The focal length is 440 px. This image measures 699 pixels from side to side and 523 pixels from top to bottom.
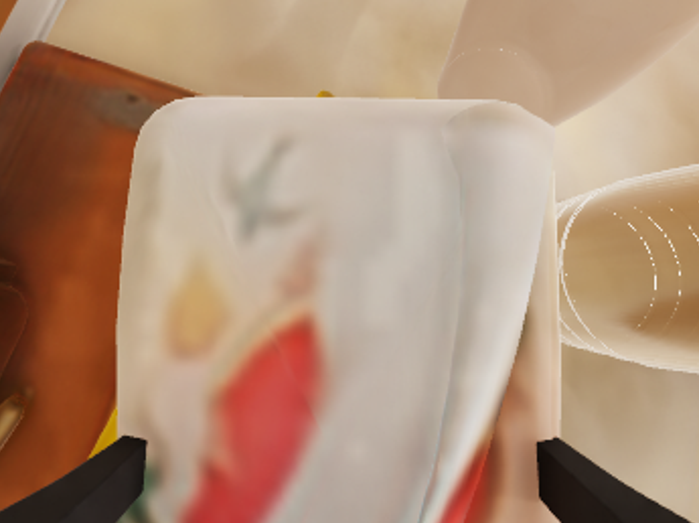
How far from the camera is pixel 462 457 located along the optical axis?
0.248 feet

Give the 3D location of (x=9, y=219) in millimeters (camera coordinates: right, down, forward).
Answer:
(-177, -24, 224)

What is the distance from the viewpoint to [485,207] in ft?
0.254

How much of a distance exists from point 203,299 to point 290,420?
0.092 feet

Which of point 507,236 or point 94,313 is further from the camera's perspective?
point 94,313

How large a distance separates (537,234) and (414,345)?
0.030 m

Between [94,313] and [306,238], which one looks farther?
[94,313]

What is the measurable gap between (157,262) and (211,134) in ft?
0.094

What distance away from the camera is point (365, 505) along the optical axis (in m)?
0.086

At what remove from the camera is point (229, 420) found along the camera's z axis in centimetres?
8.7

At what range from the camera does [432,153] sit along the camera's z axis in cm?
9.0

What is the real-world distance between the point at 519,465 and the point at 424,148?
0.062m

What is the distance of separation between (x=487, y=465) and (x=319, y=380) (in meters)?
0.034

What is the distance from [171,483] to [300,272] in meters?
0.045

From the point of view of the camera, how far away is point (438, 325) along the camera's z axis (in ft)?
0.288

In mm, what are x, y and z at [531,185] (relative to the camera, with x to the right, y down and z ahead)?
(33, -14, 79)

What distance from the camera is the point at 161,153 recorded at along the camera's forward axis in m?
0.091

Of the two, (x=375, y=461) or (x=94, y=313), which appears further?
(x=94, y=313)

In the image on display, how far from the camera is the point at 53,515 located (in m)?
0.066

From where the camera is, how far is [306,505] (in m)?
0.086

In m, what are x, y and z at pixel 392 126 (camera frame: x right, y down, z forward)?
(0.009, -0.029, 0.090)
